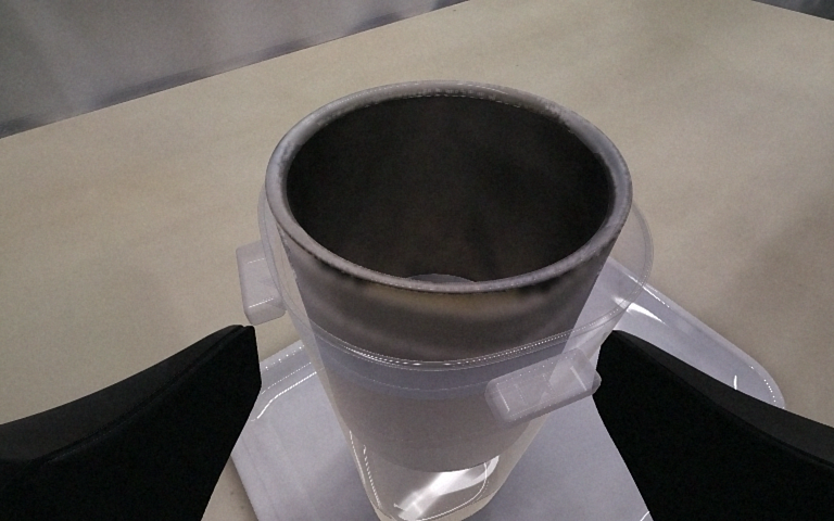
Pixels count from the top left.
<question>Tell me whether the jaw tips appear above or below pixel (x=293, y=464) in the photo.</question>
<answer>In the photo, the jaw tips are above pixel (x=293, y=464).</answer>
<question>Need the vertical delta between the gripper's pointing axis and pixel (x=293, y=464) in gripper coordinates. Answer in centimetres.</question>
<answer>Go 10.2 cm down.</answer>
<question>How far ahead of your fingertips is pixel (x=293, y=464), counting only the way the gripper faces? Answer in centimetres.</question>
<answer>Roughly 5.8 cm.</answer>
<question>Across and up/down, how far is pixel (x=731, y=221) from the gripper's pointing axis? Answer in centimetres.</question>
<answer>Go 25.1 cm right and 2.2 cm down.</answer>
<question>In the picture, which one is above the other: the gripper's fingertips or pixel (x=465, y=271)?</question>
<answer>Pixel (x=465, y=271) appears above the gripper's fingertips in the picture.</answer>
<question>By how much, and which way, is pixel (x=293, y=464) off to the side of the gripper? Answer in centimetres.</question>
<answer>I'd say 6.5 cm left.</answer>
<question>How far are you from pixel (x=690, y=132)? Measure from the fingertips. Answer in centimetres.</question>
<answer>It measures 44.5 cm.</answer>
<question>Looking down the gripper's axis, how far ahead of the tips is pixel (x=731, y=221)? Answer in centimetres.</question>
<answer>22.8 cm or so.</answer>
